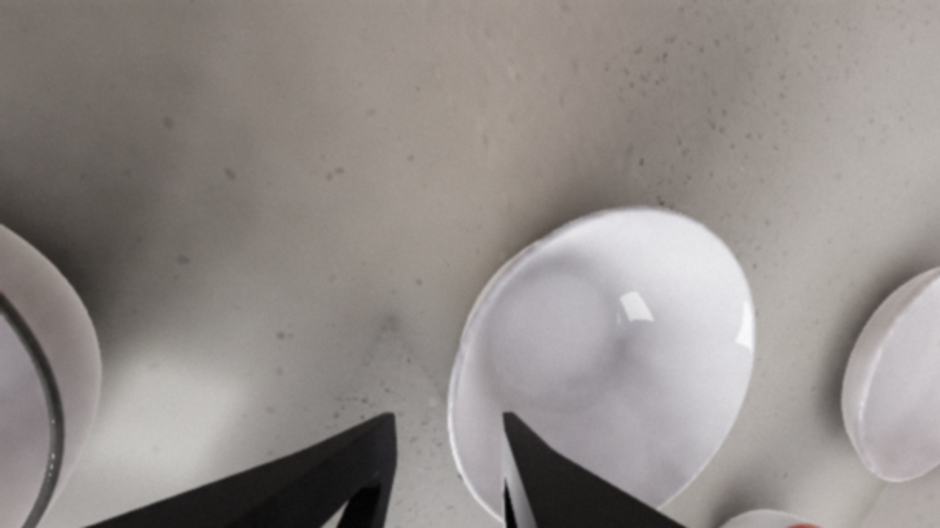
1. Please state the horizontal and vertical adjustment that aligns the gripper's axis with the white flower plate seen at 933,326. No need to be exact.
right 32 centimeters, down 4 centimeters
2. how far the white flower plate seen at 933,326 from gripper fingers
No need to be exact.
36 centimeters
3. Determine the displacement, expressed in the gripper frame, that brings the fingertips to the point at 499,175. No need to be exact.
right 1 centimeter, up 7 centimeters, forward 8 centimeters
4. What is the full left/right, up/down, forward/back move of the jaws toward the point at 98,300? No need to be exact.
left 12 centimeters, up 3 centimeters, forward 3 centimeters
